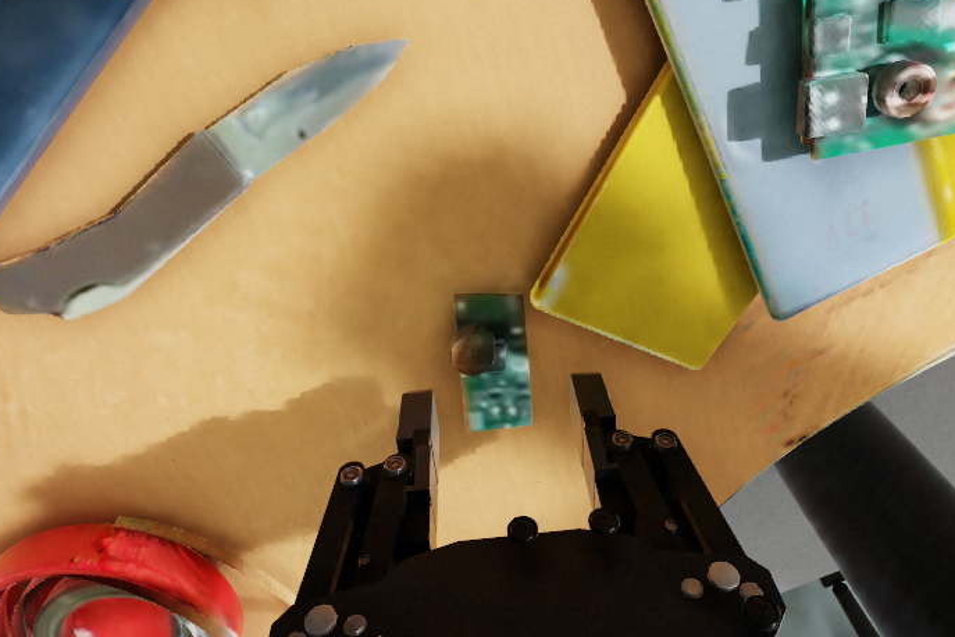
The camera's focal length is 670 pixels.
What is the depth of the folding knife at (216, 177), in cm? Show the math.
Real size ≈ 12.2 cm
Opposite edges: (6, 314), (394, 63)
Apparent size = √((394 − 6)² + (314 − 63)²) = 462 px
Distance = focal length × real size / apparent size = 670 × 12.2 / 462 = 17.7 cm
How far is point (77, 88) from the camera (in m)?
0.153
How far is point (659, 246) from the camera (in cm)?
18.3
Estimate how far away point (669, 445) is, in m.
0.153
